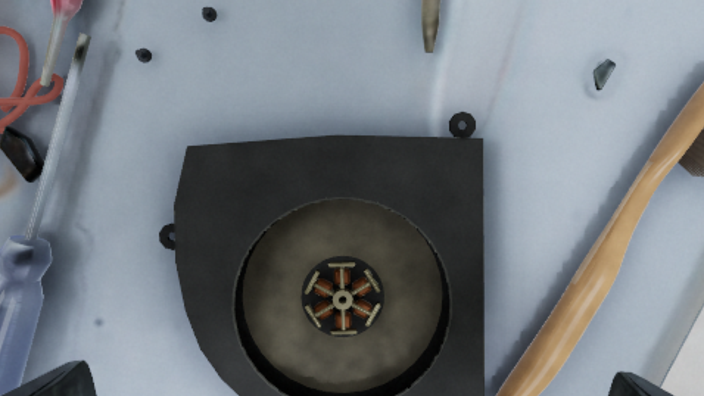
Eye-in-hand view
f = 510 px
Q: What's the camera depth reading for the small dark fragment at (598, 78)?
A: 0.146 m.
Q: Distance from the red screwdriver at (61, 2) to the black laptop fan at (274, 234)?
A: 0.085 m.
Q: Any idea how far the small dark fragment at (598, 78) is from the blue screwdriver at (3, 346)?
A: 0.184 m.
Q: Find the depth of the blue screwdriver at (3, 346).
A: 0.140 m.
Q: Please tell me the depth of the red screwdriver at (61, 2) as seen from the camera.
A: 0.136 m.
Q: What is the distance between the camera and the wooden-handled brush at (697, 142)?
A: 0.140 m.
